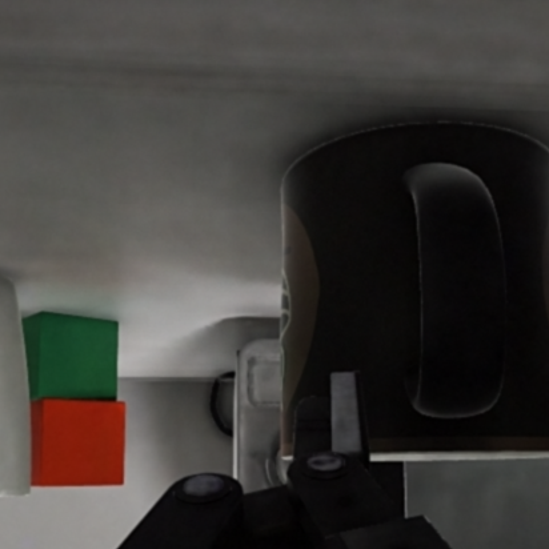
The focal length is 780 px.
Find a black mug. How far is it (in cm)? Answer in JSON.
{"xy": [465, 348], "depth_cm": 16.4}
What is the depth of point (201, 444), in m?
0.75
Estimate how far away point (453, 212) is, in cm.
16.8
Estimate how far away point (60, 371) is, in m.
0.45
